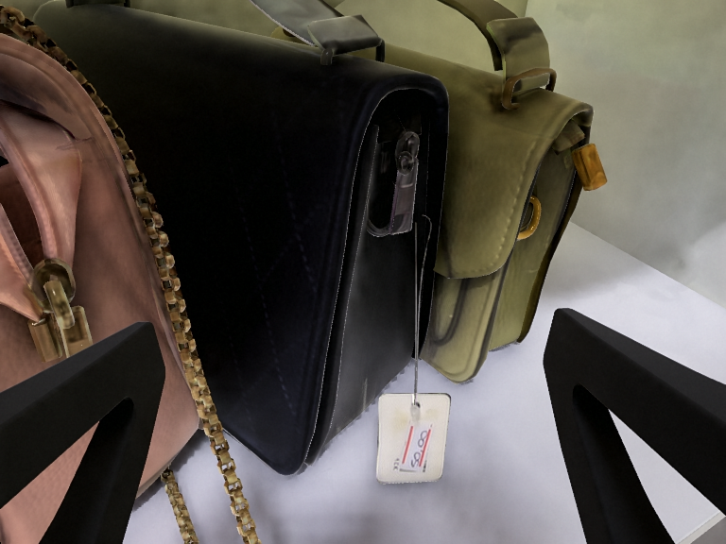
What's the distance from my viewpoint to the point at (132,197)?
15.2 centimetres.

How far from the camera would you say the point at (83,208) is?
14.6 centimetres.

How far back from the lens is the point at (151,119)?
21.1 centimetres.

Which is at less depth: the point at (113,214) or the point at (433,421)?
The point at (113,214).

